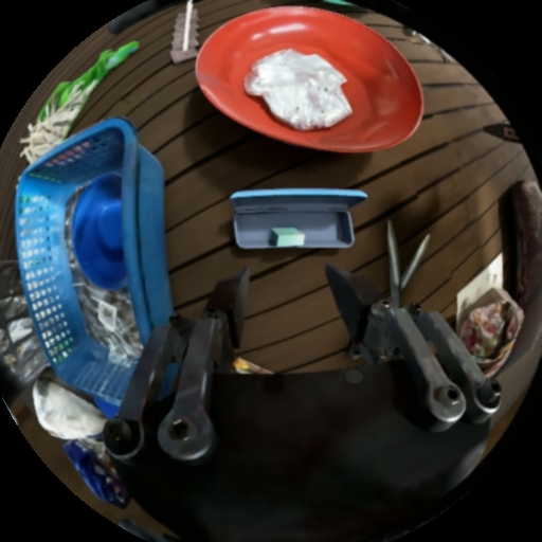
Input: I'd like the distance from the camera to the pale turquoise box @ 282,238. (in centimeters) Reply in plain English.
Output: Relative to the camera, the pale turquoise box @ 282,238 sits at a depth of 23.5 centimeters.
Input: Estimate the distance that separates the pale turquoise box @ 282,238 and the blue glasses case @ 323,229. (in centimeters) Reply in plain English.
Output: The estimated distance from the blue glasses case @ 323,229 to the pale turquoise box @ 282,238 is 7.6 centimeters.
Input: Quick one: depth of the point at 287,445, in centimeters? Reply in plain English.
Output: Relative to the camera, the point at 287,445 sits at a depth of 2.9 centimeters.
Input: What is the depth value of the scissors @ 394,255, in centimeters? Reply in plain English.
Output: The depth of the scissors @ 394,255 is 28.3 centimeters.
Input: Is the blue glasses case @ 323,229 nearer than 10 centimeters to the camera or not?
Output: No
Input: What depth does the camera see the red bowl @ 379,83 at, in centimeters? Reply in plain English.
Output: The camera is separated from the red bowl @ 379,83 by 19.0 centimeters.
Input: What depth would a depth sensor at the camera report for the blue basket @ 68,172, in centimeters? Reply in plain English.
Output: The estimated depth of the blue basket @ 68,172 from the camera is 18.8 centimeters.
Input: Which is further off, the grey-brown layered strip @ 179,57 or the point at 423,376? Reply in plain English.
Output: Of the grey-brown layered strip @ 179,57 and the point at 423,376, the one farther from the camera is the grey-brown layered strip @ 179,57.
